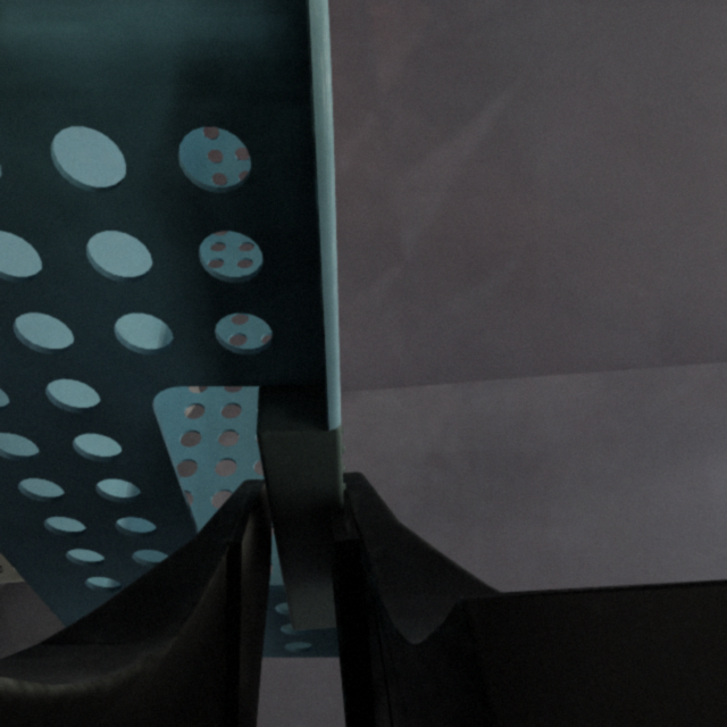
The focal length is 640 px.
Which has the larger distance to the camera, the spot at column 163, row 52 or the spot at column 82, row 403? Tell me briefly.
The spot at column 82, row 403.

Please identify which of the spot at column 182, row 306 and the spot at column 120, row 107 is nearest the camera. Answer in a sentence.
Pretty sure it's the spot at column 120, row 107.

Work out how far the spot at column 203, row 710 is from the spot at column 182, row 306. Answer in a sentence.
I'd say 56 millimetres.

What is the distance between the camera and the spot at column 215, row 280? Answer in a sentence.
I'd estimate 93 millimetres.

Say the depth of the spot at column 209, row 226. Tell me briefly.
Close to 87 millimetres.

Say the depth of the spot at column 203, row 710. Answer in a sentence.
I'd say 84 millimetres.

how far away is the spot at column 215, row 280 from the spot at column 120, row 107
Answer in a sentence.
It comes to 26 millimetres.

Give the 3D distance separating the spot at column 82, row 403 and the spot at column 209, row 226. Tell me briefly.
Looks like 143 millimetres.

